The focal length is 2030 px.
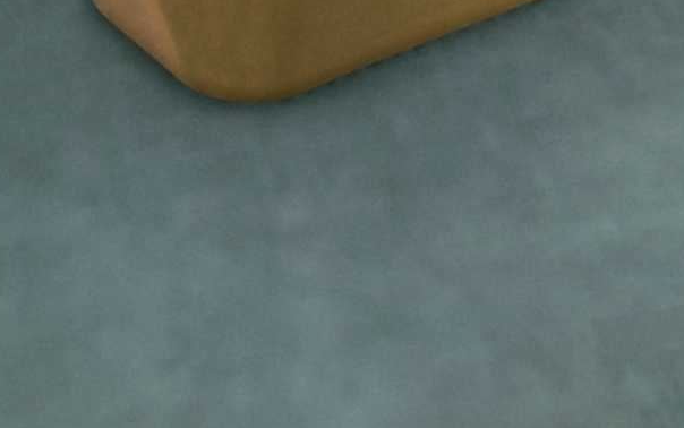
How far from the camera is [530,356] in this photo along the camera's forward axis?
51.7cm

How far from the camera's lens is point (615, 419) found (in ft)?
1.645

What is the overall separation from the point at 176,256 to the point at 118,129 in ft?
0.184

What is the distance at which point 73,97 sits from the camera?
0.595 m

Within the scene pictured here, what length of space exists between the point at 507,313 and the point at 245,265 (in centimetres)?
7.2

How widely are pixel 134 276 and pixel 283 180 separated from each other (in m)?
0.054

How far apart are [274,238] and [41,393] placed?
0.079 m

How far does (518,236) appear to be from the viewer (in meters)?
0.549

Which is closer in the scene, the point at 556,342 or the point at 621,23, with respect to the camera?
the point at 556,342

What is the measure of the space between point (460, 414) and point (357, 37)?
13.4 cm

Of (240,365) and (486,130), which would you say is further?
(486,130)

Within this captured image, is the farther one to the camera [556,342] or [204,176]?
[204,176]

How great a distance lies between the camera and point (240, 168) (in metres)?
0.571

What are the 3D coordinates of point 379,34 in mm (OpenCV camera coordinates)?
(11, -53, 594)

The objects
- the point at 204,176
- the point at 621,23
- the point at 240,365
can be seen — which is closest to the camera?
the point at 240,365

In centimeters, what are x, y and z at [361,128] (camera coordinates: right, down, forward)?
(0.6, -2.5, 58.2)

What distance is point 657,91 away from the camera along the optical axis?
59.2cm

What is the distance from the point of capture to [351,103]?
590 mm

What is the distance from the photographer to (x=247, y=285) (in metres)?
0.537

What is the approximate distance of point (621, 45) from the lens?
0.607 metres

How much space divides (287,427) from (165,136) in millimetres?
116

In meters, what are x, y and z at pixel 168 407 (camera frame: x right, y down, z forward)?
(-0.043, 0.048, 0.507)

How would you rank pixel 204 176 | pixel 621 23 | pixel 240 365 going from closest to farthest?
pixel 240 365
pixel 204 176
pixel 621 23
